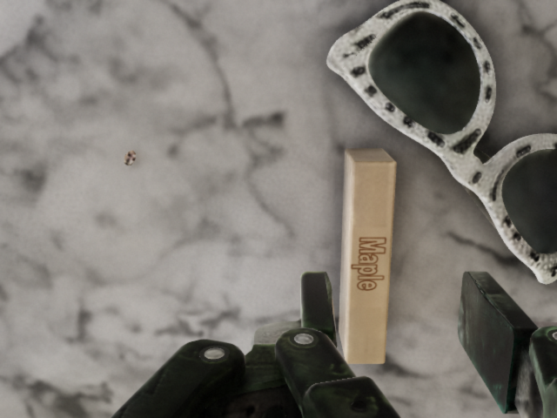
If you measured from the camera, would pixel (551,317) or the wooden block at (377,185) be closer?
the wooden block at (377,185)
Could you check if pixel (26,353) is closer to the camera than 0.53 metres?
yes
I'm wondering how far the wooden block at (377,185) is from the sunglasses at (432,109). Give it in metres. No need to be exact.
0.03 metres
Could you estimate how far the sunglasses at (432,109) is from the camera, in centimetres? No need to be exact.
19 centimetres
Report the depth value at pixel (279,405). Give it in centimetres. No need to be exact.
12 centimetres
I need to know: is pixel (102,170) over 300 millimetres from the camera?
no
